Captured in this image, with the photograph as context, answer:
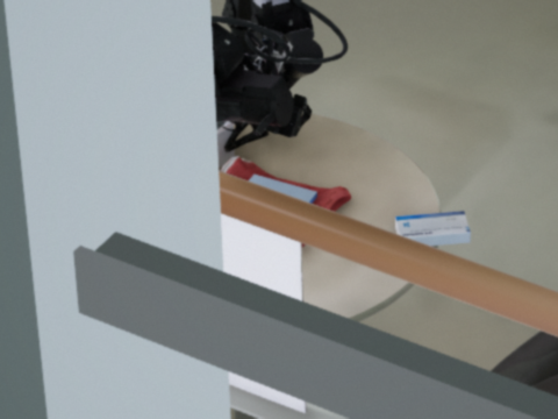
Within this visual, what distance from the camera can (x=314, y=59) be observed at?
4164 mm

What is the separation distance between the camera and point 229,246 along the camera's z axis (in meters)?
3.520

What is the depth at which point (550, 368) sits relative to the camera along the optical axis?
14.178 feet

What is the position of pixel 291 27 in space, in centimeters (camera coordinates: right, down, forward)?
(2.0, -29.4, 427.2)

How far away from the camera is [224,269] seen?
3.551m

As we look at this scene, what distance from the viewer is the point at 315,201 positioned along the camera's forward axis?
412.5cm

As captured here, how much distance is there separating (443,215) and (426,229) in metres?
0.045

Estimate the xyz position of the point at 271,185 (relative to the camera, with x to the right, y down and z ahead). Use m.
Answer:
(-0.012, -0.037, 4.147)

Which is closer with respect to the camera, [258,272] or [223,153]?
[258,272]

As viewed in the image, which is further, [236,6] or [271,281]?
[236,6]

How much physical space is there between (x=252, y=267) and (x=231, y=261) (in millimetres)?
33

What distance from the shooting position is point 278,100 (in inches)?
152.32

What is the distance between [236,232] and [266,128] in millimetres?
521

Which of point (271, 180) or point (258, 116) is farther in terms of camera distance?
point (271, 180)

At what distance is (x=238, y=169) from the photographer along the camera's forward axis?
4.181 metres

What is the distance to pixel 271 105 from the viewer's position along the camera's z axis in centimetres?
386.7

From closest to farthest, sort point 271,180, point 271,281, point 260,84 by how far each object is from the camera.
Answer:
point 271,281
point 260,84
point 271,180

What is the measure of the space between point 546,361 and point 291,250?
99.7cm

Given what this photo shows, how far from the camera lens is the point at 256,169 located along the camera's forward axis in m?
4.207

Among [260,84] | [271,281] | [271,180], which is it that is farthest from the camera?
[271,180]

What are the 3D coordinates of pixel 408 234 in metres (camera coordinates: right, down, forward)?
(0.199, 0.038, 4.059)

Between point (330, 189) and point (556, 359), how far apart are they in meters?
0.501

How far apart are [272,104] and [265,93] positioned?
18mm
